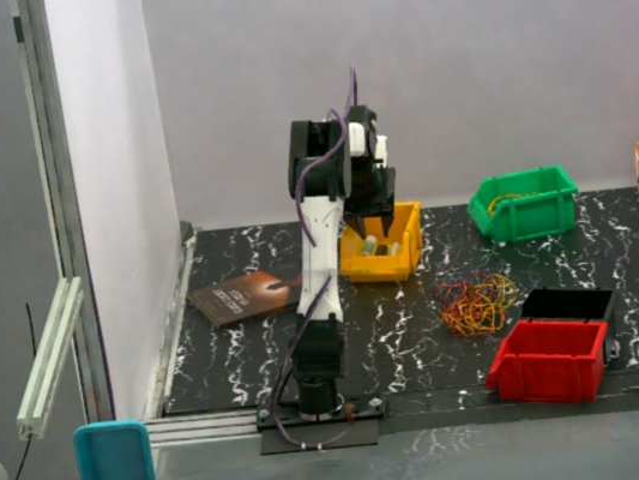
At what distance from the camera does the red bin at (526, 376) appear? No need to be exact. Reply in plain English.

3.5 metres.

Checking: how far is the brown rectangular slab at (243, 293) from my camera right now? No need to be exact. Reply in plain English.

Roughly 4.0 metres from the viewpoint.

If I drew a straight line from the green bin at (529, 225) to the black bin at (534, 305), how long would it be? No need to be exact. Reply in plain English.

Estimated: 0.4 metres.

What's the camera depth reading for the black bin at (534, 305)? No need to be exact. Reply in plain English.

3.7 metres.

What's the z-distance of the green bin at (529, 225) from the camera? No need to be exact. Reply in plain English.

Roughly 4.1 metres from the viewpoint.

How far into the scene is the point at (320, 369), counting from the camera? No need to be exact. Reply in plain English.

The point at (320, 369) sits about 3.6 metres away.

